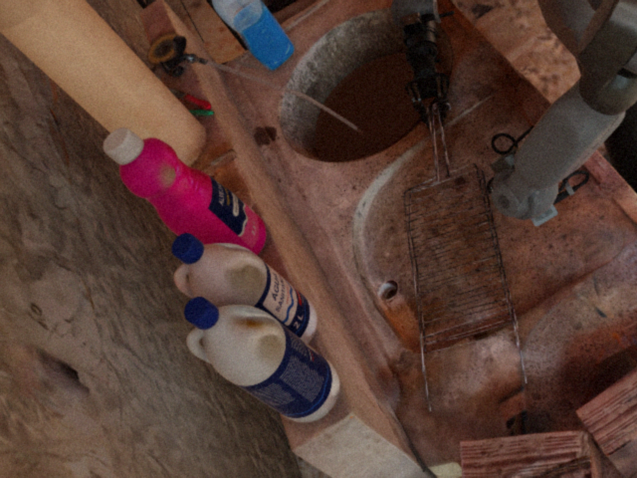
For this image, determine the depth of the blue liquid bottle at (246, 13). (Unit: meters) Number only.

1.96

Work out how far point (177, 397) is from the camera's viewpoint. (Unit: meters) Number only.

2.09

Are the camera and point (602, 74) separated by more than 0.8 m?

yep

Now determine: the pink bottle at (200, 195) or point (385, 268), which is farther from the camera?

point (385, 268)

Is it point (480, 44) or point (212, 253) that's closer to the camera?

point (212, 253)

Along the viewing direction, how far away is the white bleach bottle at (299, 390) in meters? Number only.

1.14

At what distance from the camera does point (606, 370) appear in meters? Number only.

1.34

Estimate the true distance between point (602, 74) and the blue liquid bottle at (246, 13). (Unit: meters) Number only.

1.16

